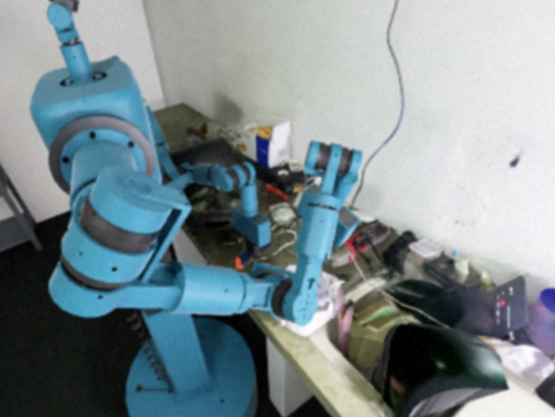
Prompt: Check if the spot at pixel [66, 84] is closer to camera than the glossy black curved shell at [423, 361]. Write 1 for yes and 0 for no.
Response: 1

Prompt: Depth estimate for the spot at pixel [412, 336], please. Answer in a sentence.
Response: The spot at pixel [412, 336] lies at roughly 828 mm from the camera.

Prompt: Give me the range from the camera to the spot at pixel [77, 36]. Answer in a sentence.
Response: The distance from the camera to the spot at pixel [77, 36] is 558 mm.

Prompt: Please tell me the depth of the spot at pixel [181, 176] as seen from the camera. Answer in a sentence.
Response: The estimated depth of the spot at pixel [181, 176] from the camera is 1055 mm.

